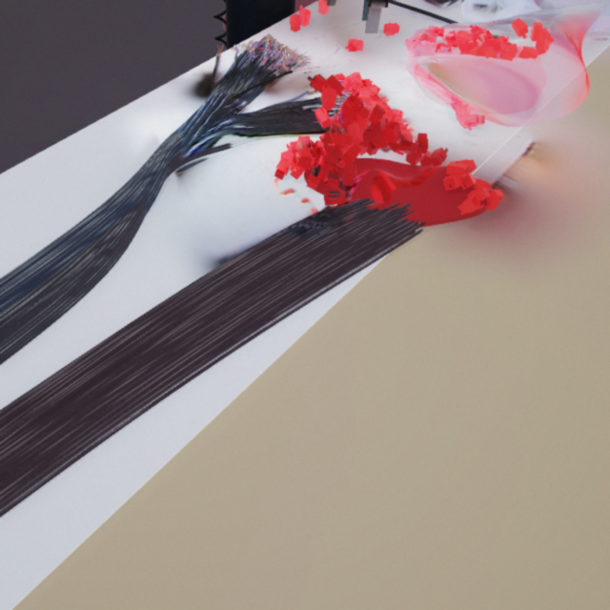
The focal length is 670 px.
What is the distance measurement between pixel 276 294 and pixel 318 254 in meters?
0.087

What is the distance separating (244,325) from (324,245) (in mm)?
168

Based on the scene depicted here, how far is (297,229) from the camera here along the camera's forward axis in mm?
944

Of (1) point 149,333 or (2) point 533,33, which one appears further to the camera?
(2) point 533,33

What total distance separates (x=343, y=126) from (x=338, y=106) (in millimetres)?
103

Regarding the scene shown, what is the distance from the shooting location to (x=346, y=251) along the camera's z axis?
36.57 inches

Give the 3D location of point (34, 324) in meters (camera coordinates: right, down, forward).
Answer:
(-0.333, 0.024, 0.829)

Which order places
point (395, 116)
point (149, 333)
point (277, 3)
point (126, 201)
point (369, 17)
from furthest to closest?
point (277, 3), point (369, 17), point (395, 116), point (126, 201), point (149, 333)

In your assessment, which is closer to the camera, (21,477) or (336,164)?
(21,477)

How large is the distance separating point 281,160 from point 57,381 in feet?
1.621

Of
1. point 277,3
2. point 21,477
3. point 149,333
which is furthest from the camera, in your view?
point 277,3

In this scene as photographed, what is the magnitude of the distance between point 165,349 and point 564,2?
1.108 metres

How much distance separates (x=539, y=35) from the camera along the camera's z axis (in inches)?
46.93

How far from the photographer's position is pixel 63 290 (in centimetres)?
85.6

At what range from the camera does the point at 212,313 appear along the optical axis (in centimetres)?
83.9

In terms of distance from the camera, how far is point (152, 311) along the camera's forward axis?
84.5cm

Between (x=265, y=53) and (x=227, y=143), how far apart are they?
0.254m

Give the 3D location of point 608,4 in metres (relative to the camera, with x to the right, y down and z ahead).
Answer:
(0.620, -0.614, 1.372)

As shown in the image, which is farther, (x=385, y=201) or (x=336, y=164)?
(x=336, y=164)

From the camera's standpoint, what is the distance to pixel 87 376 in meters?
0.765

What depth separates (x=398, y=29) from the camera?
137.9 cm

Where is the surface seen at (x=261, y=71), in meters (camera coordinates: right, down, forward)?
(-0.079, -0.422, 1.218)

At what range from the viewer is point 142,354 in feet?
2.584
